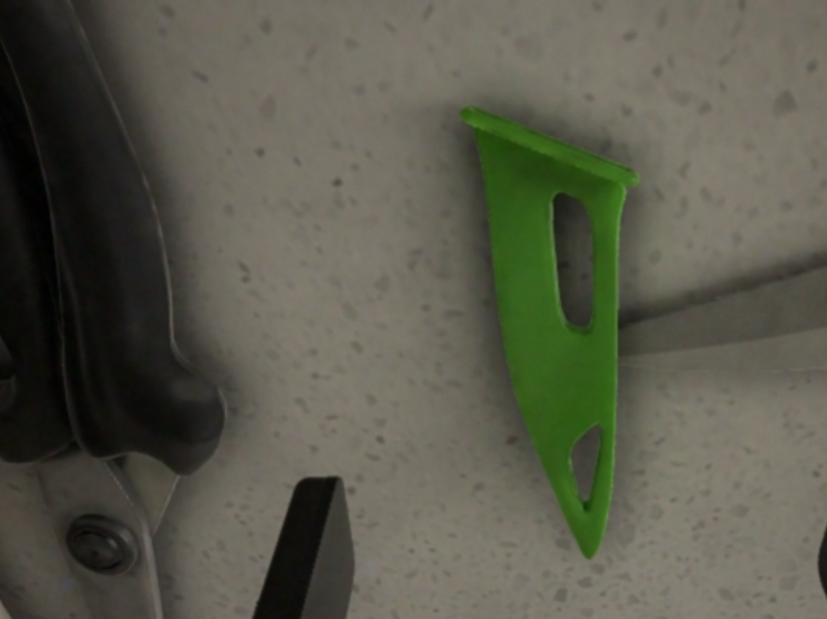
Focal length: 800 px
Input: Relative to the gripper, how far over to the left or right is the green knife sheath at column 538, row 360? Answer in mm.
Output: Left: 6 mm.
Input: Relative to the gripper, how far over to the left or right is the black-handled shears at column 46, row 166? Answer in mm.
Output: Left: 102 mm.
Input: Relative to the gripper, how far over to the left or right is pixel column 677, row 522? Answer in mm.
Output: Right: 31 mm.
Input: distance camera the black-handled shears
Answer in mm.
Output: Approximately 155 mm.
